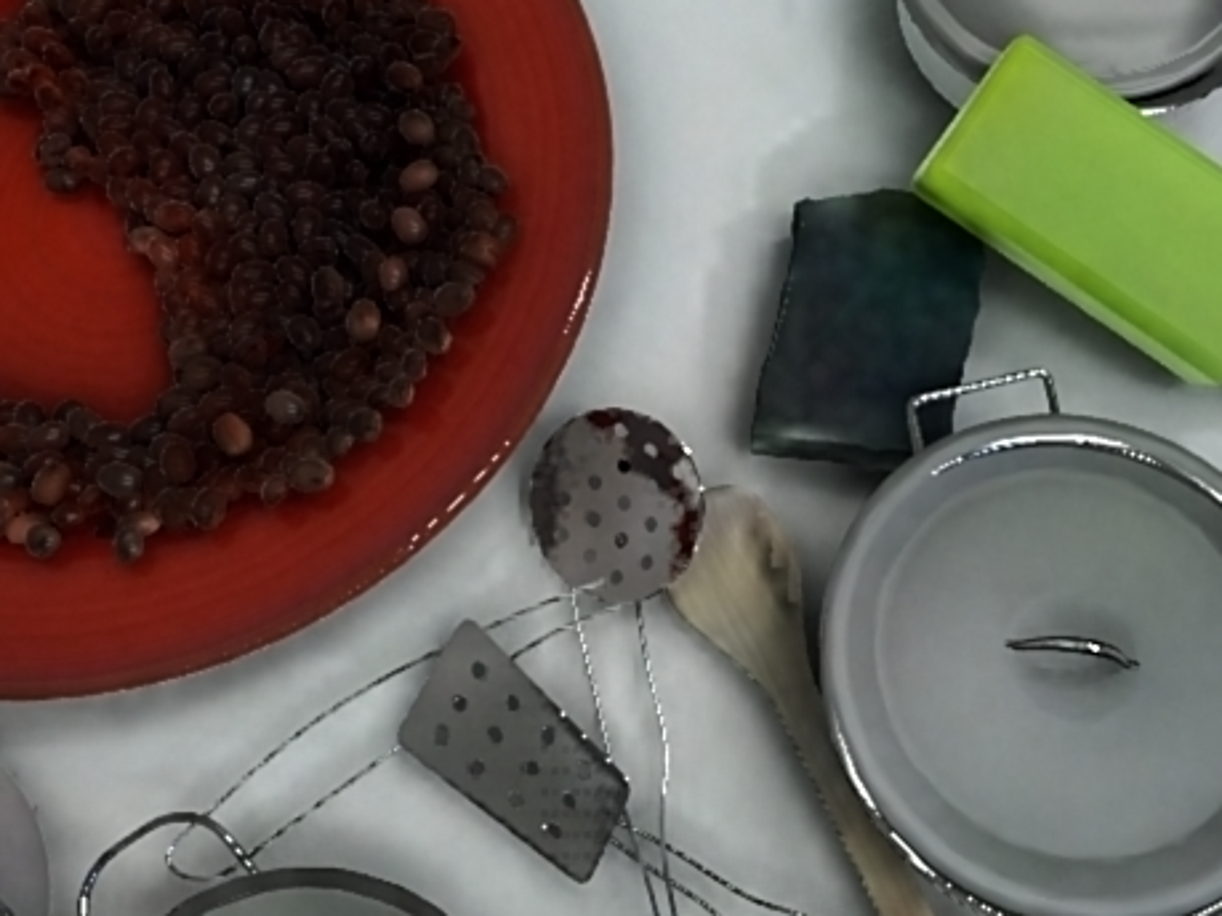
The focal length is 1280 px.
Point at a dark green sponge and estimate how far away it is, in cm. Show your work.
Position in the image: (831, 374)
Edge pixels: (845, 463), (900, 189)
Span in pixels = sqrt((900 - 845)^2 + (463 - 189)^2) = 279 px
True span ≈ 6.9 cm
Depth = focal length * true span / span in pixels = 1280 * 6.9 / 279 = 31.7 cm
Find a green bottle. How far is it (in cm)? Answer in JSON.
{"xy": [1127, 187], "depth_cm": 28.4}
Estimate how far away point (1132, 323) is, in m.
0.288
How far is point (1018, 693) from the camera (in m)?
0.253
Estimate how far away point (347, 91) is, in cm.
33.7
